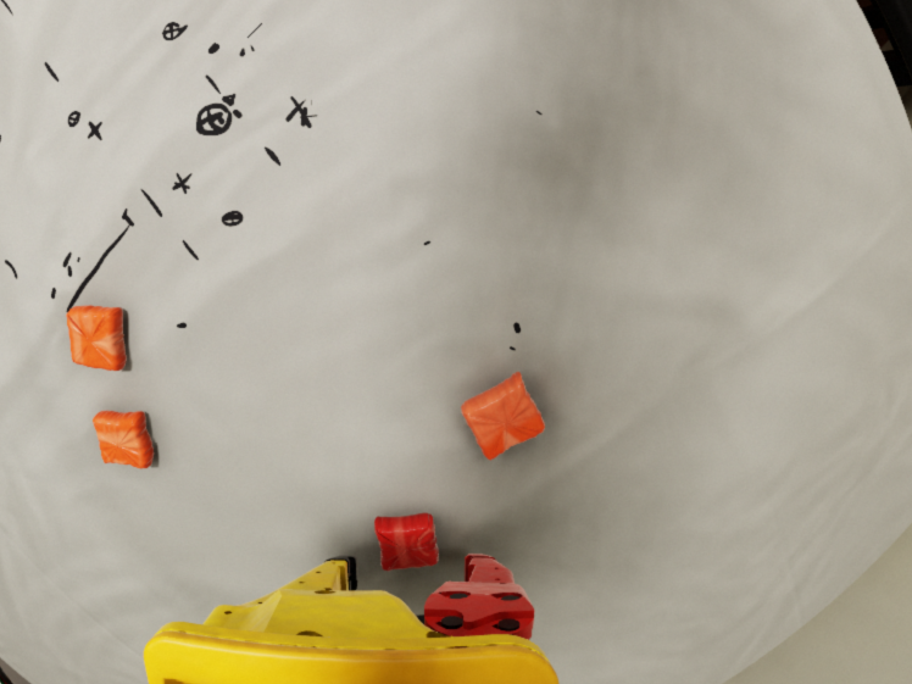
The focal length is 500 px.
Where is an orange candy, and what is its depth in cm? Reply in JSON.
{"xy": [506, 424], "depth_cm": 14.8}
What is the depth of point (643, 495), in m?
0.166
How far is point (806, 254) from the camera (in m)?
0.139
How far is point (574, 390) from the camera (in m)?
0.155
